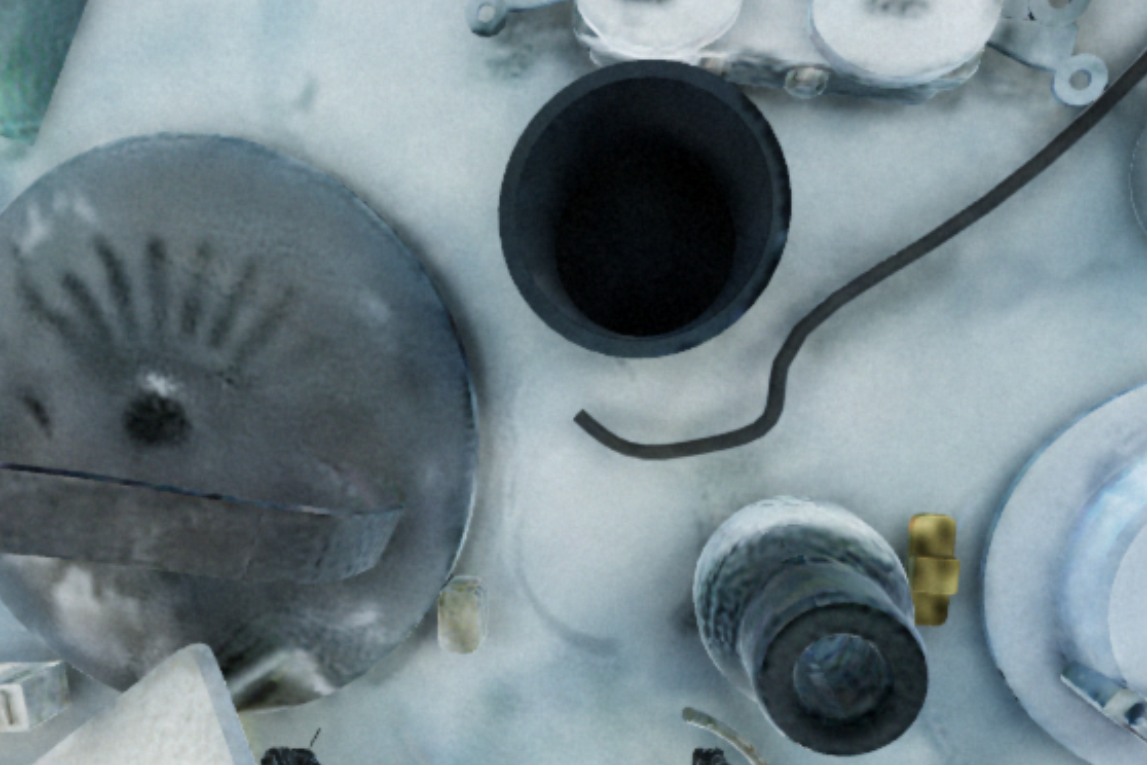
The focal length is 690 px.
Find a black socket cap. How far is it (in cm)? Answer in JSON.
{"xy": [615, 243], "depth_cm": 12.4}
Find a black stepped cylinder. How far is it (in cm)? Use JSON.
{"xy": [802, 570], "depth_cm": 11.0}
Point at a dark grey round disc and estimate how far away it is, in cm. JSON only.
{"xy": [210, 439], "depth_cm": 13.9}
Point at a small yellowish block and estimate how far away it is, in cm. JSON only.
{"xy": [463, 601], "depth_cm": 13.8}
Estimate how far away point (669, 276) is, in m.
0.123
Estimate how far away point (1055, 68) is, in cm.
10.7
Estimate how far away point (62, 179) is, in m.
0.141
